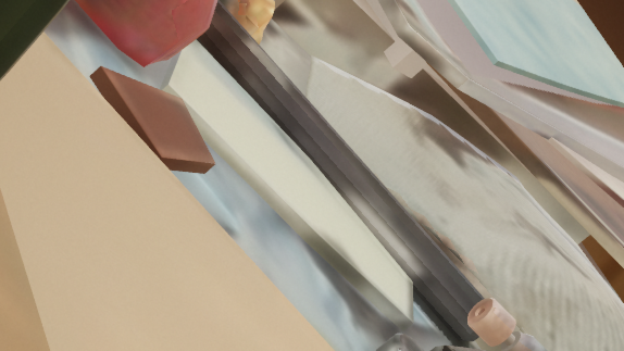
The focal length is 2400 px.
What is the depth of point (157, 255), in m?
0.546
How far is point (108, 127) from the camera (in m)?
0.574
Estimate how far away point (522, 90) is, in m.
0.755
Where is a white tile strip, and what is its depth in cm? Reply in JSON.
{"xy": [248, 133], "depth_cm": 65.4}
